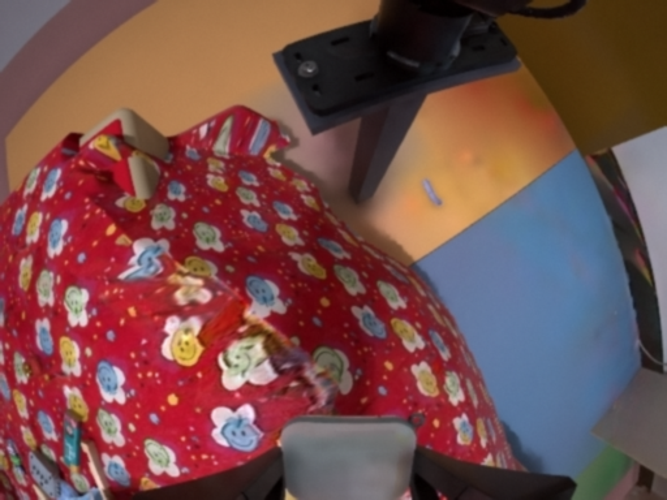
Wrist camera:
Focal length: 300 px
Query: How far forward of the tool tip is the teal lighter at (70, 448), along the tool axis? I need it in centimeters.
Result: ~7.1 centimeters.
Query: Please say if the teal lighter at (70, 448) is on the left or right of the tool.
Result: Left.
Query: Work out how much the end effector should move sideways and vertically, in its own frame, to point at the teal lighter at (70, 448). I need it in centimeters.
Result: Left: 27.3 centimeters, down: 10.8 centimeters.
